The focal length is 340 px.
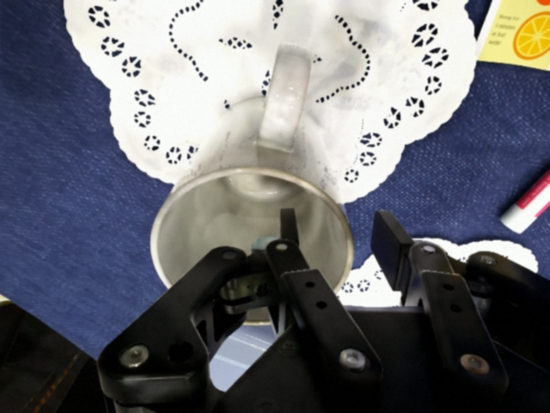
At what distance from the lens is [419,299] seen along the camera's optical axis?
0.335 ft

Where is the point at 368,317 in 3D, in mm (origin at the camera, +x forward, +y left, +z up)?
(93, -26, -30)

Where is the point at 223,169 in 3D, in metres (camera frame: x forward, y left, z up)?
(0.129, 0.019, 0.014)

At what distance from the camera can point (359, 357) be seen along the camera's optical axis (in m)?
0.071

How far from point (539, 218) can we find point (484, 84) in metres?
0.135

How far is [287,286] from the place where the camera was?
0.097 m

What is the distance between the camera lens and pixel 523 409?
2.70 inches

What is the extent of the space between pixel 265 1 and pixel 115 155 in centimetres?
15.5

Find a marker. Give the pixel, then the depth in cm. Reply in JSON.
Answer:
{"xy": [522, 212], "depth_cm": 26.1}

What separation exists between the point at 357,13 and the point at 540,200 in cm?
19.2

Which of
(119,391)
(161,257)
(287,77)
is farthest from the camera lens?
(161,257)

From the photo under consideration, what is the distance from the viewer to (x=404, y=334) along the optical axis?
0.087 m

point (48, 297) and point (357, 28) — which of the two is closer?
point (357, 28)

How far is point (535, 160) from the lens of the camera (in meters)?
0.257

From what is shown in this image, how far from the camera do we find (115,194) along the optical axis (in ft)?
0.928

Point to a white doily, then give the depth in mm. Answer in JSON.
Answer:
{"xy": [375, 26], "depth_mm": 205}

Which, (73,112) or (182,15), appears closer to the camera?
(182,15)

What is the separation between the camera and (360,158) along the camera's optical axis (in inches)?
10.19

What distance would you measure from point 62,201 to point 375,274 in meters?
0.285
